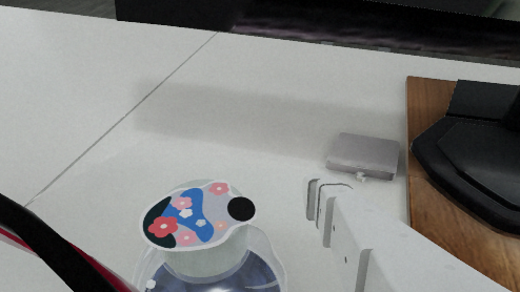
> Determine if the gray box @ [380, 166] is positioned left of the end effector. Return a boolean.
false
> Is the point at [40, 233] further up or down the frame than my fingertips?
down
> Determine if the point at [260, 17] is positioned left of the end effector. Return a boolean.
false
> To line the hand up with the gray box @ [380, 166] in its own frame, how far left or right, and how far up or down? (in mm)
right: 112 millimeters; down: 85 millimeters
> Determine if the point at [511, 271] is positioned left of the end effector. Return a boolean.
false
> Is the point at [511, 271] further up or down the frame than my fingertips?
down
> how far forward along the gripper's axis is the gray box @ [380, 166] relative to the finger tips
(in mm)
181 millimeters
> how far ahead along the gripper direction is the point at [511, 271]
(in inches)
3.2 inches
